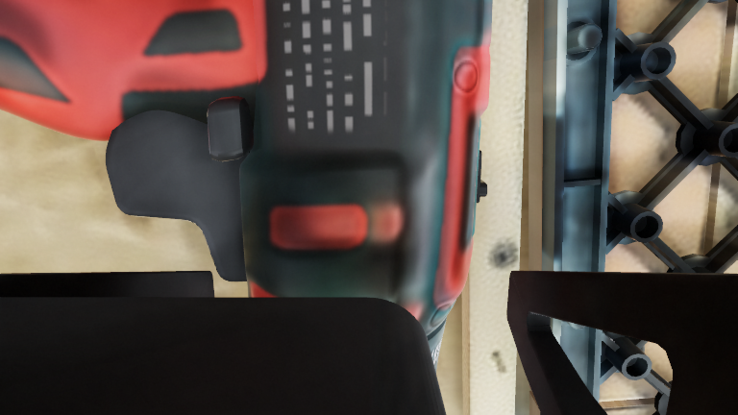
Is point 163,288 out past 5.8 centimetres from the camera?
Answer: yes
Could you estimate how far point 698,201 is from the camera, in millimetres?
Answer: It's 132 millimetres away.
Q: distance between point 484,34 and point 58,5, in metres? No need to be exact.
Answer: Best guess: 0.09 metres.
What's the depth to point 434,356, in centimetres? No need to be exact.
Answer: I'd estimate 11 centimetres.
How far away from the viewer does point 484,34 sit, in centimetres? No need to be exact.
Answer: Close to 10 centimetres.
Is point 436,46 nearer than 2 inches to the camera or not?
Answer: no
